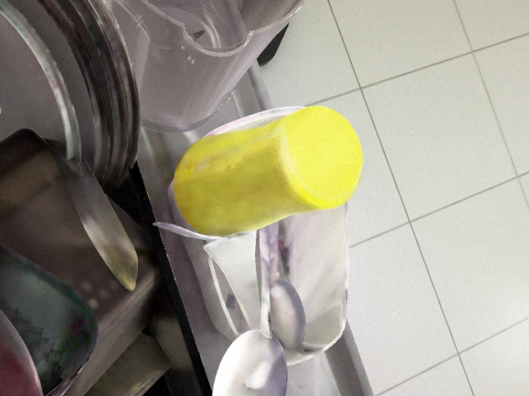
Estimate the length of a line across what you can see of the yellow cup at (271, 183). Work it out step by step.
True span ~ 5.9 cm
Opposite edges: (255, 127), (281, 219)
Apparent span = sqrt((281 - 255)**2 + (219 - 127)**2) = 96 px
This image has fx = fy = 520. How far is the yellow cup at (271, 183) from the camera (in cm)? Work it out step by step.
Distance from the camera = focal length * true span / apparent span = 520 * 5.9 / 96 = 32.0 cm
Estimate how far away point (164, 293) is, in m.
0.399
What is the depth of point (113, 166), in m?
0.378
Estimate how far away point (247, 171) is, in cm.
30.9
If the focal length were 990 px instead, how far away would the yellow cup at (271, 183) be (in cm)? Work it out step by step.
Distance from the camera = focal length * true span / apparent span = 990 * 5.9 / 96 = 60.8 cm
